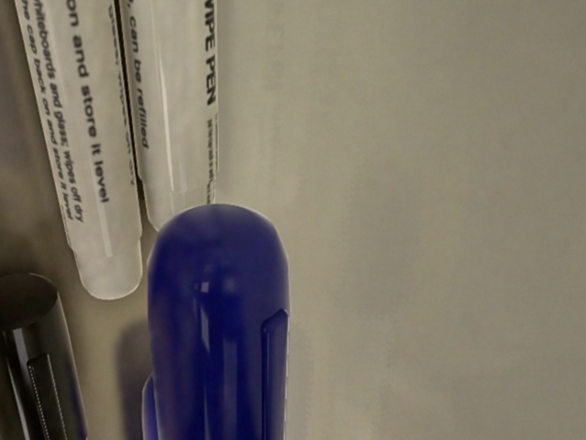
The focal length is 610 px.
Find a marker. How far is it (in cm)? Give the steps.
Pixel: (160, 10)
Opposite edges: (124, 46), (216, 45)
Span in the image = √((216 - 124)² + (46 - 45)²) = 92 px
Actual span ≈ 1.6 cm
Distance = focal length · actual span / span in the image = 610 · 1.6 / 92 = 10.6 cm
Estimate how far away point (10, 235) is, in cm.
12.4
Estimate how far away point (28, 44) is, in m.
0.10
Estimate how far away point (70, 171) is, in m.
0.11
